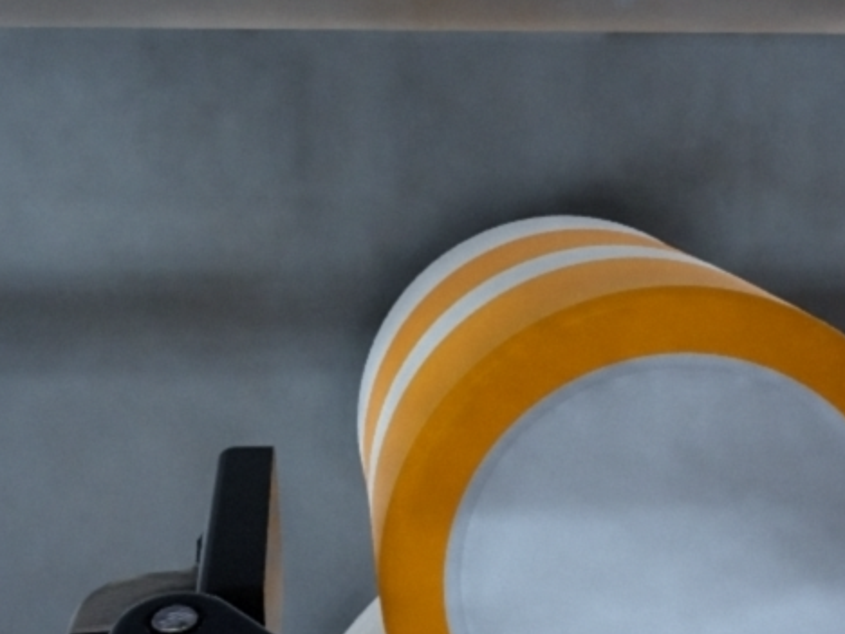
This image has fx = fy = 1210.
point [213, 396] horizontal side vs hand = left
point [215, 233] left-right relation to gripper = left
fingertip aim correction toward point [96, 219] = left: 7.7 centimetres and up: 2.4 centimetres
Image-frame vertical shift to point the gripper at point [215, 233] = up
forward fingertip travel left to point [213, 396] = 4.4 centimetres
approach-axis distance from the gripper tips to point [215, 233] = 5.0 centimetres
